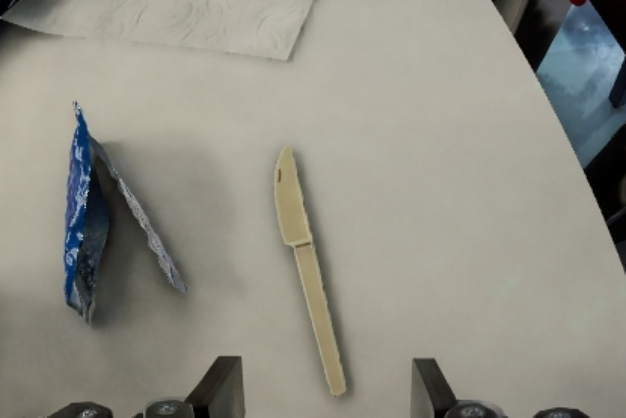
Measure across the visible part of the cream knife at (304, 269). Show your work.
Physical span ~ 13.9 cm
Edge pixels: (279, 157), (333, 395)
Span in the image = sqrt((333 - 279)**2 + (395 - 157)**2) = 244 px
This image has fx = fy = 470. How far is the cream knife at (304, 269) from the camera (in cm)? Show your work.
Distance = focal length * physical span / span in the image = 470 * 13.9 / 244 = 26.8 cm
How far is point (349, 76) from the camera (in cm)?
30.1
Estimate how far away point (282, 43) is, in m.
0.31
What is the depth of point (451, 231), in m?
0.27
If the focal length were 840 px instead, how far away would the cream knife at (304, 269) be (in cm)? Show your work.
Distance = focal length * physical span / span in the image = 840 * 13.9 / 244 = 47.9 cm
